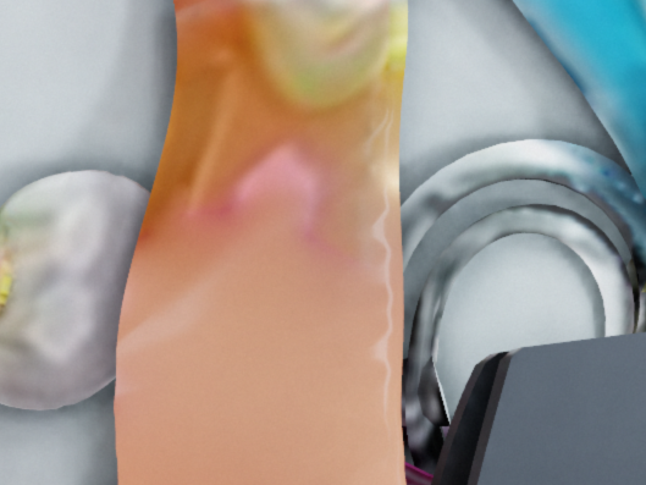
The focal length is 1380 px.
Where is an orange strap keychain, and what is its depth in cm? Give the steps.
Position in the image: (252, 263)
Opposite edges: (113, 402), (400, 396)
Span in the image = sqrt((400 - 113)**2 + (402 - 396)**2) = 287 px
Real span ~ 2.6 cm
Depth = focal length * real span / span in the image = 1380 * 2.6 / 287 = 12.5 cm
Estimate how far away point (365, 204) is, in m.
0.122
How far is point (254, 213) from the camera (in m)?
0.124
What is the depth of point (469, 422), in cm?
12.2
